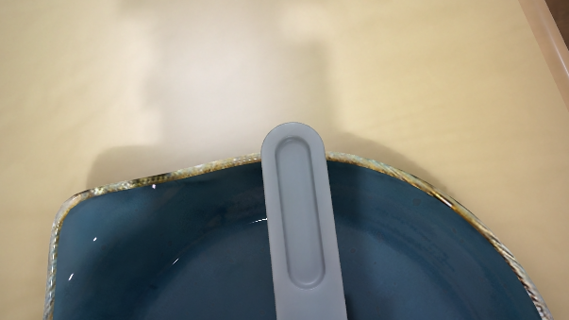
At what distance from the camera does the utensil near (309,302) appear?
approx. 14.9 cm
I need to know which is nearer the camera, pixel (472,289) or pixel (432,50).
pixel (472,289)
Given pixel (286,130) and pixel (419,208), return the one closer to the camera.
pixel (286,130)
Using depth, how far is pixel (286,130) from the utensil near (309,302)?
approx. 4.9 cm
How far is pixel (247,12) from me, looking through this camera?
approx. 27.7 cm
